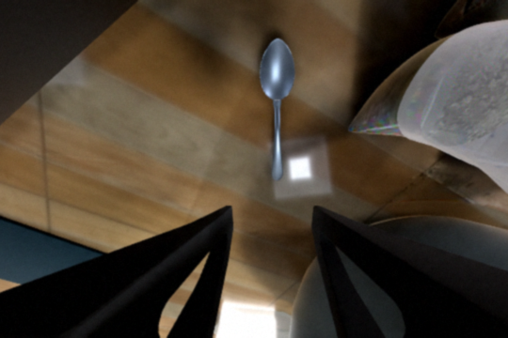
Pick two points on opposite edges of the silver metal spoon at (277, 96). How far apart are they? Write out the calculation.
True size ≈ 13.5 cm
Opposite edges: (277, 38), (277, 181)
Size in pixels = 181 - 38 = 143 px
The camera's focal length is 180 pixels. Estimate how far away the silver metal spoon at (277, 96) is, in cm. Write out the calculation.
Depth = focal length * true size / size in pixels = 180 * 13.5 / 143 = 17.0 cm
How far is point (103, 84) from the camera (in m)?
0.168
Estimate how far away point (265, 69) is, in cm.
15.4
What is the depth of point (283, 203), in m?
0.237
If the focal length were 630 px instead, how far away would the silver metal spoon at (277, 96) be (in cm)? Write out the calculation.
Depth = focal length * true size / size in pixels = 630 * 13.5 / 143 = 59.5 cm
